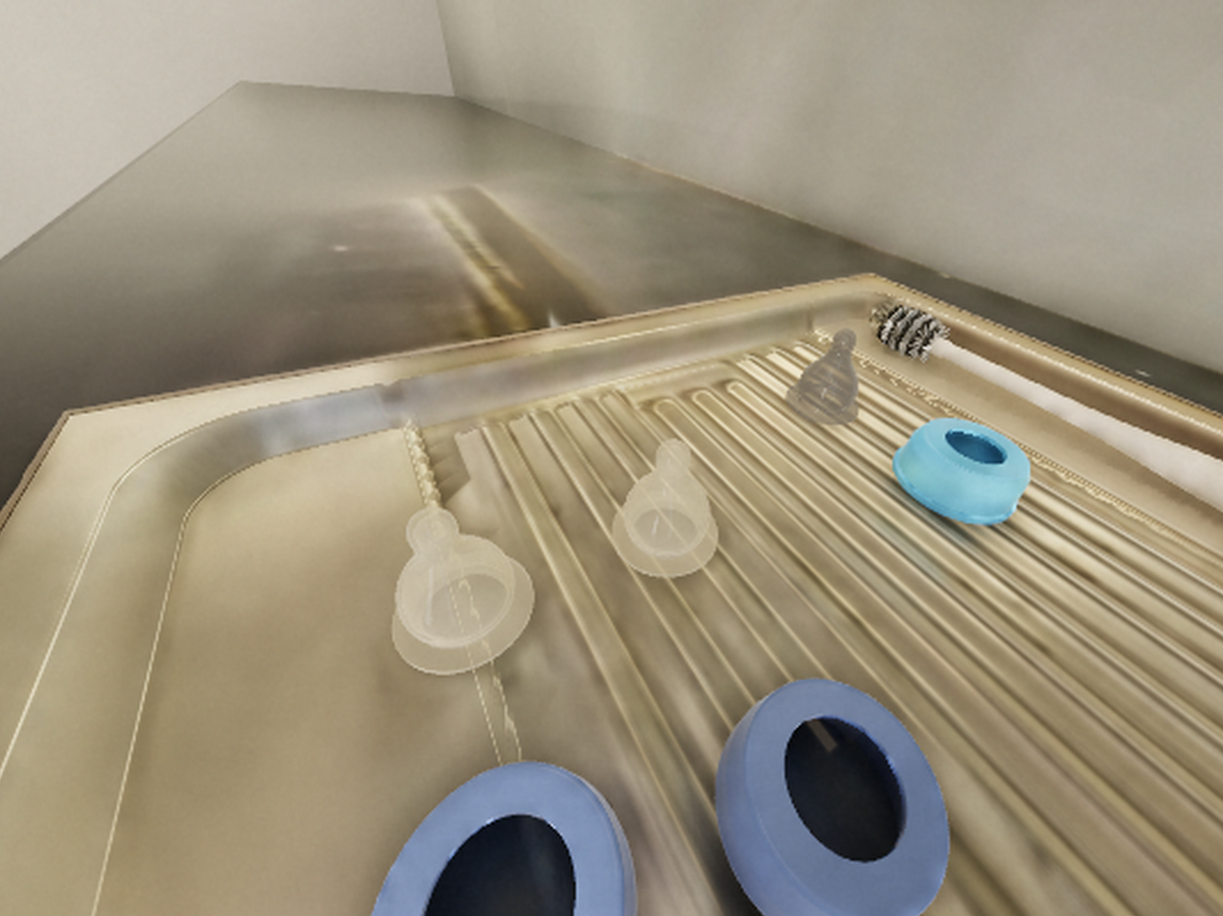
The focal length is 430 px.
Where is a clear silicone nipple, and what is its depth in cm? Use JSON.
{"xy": [483, 607], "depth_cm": 11.2}
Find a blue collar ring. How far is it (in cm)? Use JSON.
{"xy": [834, 804], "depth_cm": 8.3}
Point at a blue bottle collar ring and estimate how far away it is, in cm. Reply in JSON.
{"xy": [992, 474], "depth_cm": 16.5}
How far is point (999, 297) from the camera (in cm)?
34.5
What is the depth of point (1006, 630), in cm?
14.1
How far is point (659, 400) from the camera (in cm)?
22.3
